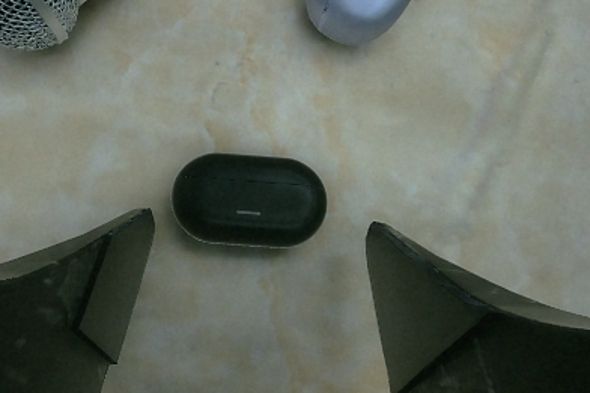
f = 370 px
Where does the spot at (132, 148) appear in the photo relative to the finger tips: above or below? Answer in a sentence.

The spot at (132, 148) appears above the finger tips in the photo.

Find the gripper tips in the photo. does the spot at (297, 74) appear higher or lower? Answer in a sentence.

In the photo, the spot at (297, 74) appears higher than the gripper tips.

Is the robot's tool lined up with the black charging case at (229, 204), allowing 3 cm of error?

Yes.

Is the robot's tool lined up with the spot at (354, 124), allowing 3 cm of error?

No.

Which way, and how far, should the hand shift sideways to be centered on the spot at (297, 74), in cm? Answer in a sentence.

Measured sideways from the fingers, the position of the spot at (297, 74) is 1.6 cm to the right.

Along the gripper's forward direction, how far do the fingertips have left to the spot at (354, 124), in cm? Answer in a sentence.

In the pointing direction, the distance still to close between the jaws and the spot at (354, 124) is 6.2 cm.

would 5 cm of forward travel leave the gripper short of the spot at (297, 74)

Yes.

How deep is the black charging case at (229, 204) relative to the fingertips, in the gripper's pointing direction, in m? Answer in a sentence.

Ignoring sideways offset, the black charging case at (229, 204) is ahead of the fingertips along the gripper's pointing direction by 0.007 m.

